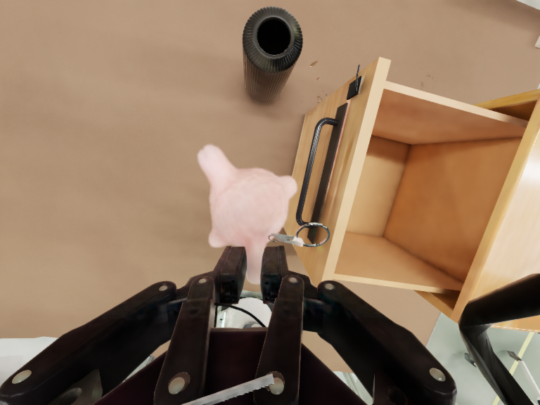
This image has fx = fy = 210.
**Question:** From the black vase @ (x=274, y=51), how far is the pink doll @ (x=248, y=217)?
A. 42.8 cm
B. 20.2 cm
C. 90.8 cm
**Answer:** A.

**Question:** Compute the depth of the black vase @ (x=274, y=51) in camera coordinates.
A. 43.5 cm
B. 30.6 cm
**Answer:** A.

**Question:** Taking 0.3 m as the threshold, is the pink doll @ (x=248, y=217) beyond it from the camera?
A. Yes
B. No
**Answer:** B.

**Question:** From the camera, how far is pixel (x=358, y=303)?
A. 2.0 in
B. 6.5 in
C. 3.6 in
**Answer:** C.

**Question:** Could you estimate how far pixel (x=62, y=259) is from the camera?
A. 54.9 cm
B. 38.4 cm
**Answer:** A.

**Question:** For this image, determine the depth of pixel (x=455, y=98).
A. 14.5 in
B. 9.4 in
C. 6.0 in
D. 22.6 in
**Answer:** D.

